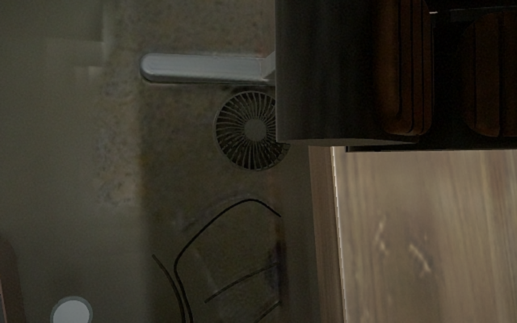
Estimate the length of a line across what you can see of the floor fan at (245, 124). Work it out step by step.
Physical size ≈ 20.7 cm
Endpoints: (235, 94), (262, 171)
Size in the image = sqrt((262 - 235)^2 + (171 - 94)^2) = 82 px
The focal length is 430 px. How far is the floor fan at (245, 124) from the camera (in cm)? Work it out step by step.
Distance from the camera = focal length * physical size / size in the image = 430 * 20.7 / 82 = 108.5 cm
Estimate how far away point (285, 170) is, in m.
1.194
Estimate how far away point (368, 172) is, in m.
0.235
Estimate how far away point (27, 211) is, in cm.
93.5
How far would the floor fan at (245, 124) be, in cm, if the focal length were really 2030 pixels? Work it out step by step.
Distance from the camera = focal length * physical size / size in the image = 2030 * 20.7 / 82 = 512.5 cm
